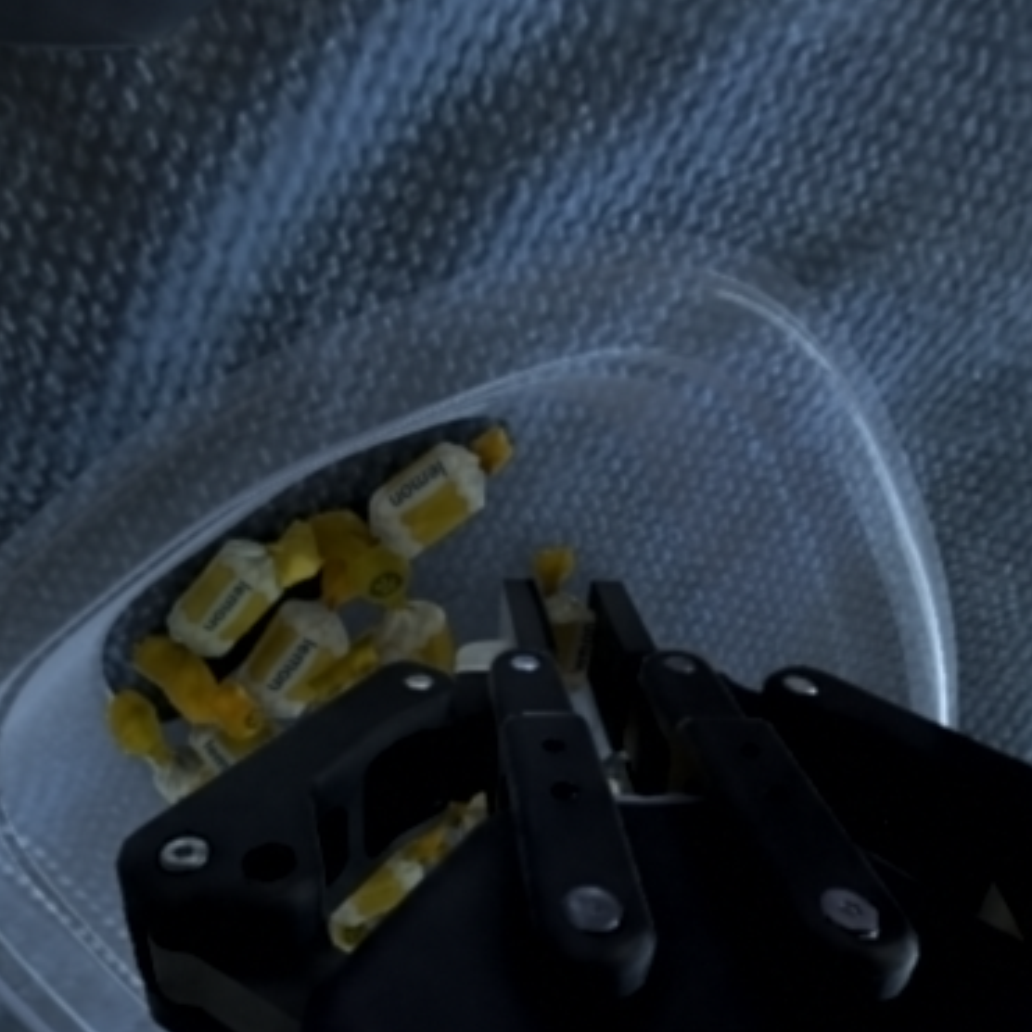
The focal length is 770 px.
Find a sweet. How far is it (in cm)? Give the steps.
Location: (240, 577)
Endpoints: (167, 697), (273, 542)
Span in pixels = sqrt((273 - 167)**2 + (697 - 542)**2) = 188 px
Physical span ~ 3.9 cm
Distance = focal length * physical span / span in pixels = 770 * 3.9 / 188 = 16.0 cm
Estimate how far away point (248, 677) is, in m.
0.16
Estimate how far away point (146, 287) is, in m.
0.13
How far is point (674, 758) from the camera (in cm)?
11.3
